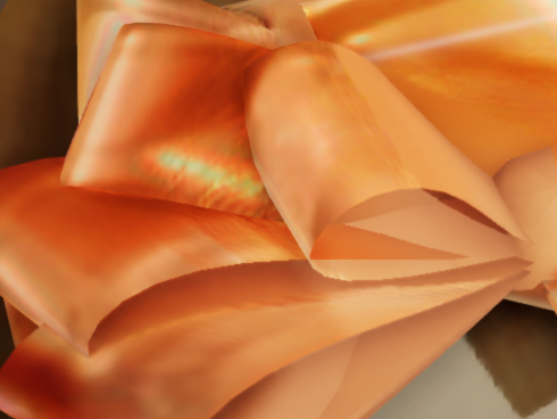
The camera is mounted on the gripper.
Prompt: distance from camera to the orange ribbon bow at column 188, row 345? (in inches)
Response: 5.6

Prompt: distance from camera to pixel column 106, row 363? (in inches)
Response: 5.5

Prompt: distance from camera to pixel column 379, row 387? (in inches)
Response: 6.4

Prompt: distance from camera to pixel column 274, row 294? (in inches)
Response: 6.0

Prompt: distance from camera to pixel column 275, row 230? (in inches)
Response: 5.9

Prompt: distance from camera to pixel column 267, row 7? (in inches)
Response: 6.8

